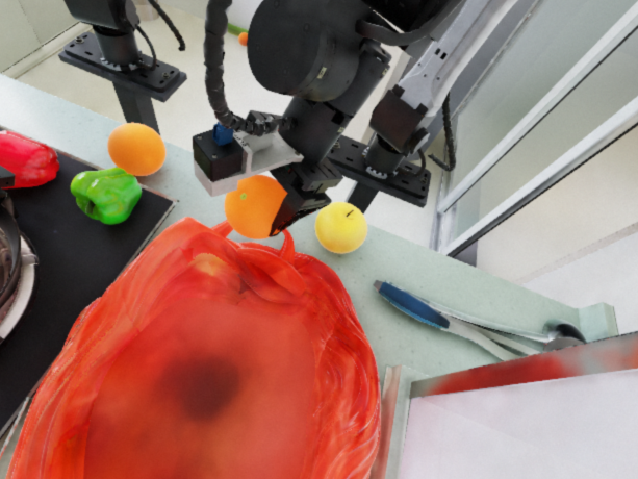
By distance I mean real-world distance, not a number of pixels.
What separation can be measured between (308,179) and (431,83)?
0.264m

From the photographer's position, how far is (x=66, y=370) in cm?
28.2

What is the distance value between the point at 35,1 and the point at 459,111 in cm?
227.0

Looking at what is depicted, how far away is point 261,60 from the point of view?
0.207 meters

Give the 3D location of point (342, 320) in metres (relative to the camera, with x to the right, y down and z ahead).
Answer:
(0.029, 0.104, 0.409)

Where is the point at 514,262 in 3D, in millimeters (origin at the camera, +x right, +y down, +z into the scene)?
(967, 117, 1636)

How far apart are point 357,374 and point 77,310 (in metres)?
0.343

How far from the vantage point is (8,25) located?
135.6cm

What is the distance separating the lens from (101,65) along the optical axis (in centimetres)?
55.6

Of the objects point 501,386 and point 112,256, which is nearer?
point 501,386

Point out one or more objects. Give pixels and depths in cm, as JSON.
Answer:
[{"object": "yellow toy apple", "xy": [348, 229], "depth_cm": 44.8}, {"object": "toy orange", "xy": [124, 144], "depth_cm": 42.8}, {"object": "metal utensil", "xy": [531, 350], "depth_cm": 49.0}, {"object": "green toy pepper", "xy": [120, 191], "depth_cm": 38.8}, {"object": "ladle", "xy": [558, 331], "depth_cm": 51.0}]

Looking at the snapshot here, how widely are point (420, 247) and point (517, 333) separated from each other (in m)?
0.192

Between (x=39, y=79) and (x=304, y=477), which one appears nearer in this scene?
(x=304, y=477)

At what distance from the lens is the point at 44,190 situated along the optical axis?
1.397ft

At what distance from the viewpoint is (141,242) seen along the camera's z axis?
16.69 inches

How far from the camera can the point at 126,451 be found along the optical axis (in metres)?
0.321

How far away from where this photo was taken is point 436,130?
1620 millimetres

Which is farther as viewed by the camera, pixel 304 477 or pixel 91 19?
pixel 91 19
